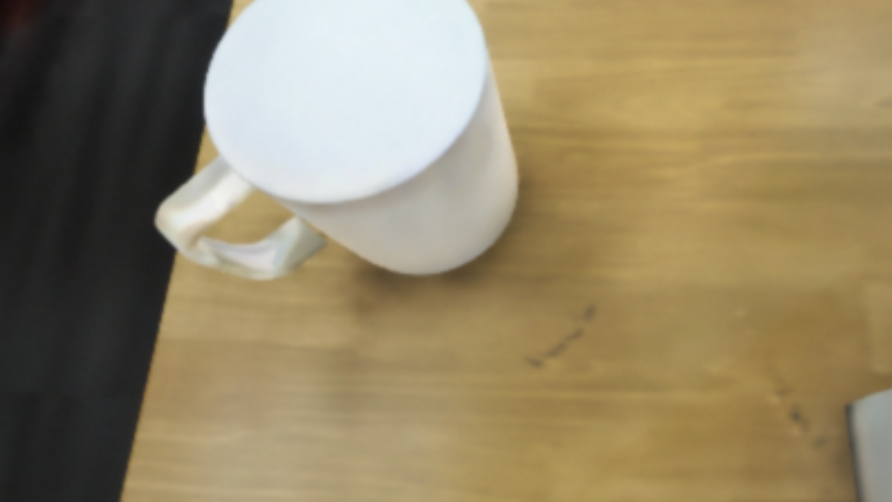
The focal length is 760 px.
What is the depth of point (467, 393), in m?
0.241
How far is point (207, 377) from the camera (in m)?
0.254
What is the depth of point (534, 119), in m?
0.270
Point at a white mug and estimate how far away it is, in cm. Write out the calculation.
Pixel: (359, 57)
Endpoints: (206, 121), (503, 112)
Span in the image = √((503 − 206)² + (121 − 112)²) = 297 px
Physical span ≈ 7.4 cm
Distance from the camera = focal length × physical span / span in the image = 760 × 7.4 / 297 = 18.9 cm
